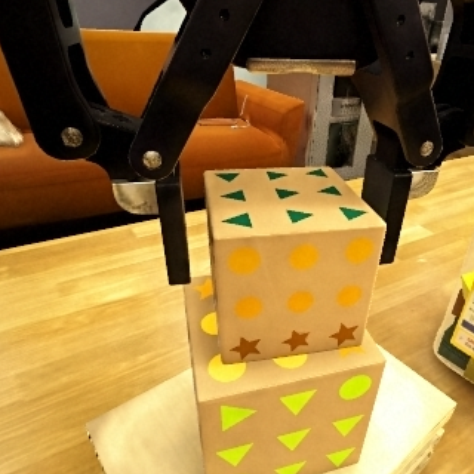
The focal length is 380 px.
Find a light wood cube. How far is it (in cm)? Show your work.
Pixel: (273, 416)
Opposite edges: (194, 392), (383, 369)
Span in the image = √((383 − 194)² + (392 − 369)²) = 190 px
Physical span ≈ 6.9 cm
Distance = focal length × physical span ÷ span in the image = 380 × 6.9 ÷ 190 = 13.8 cm
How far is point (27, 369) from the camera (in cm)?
28.5
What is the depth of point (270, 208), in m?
0.123
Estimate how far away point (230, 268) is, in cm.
11.2
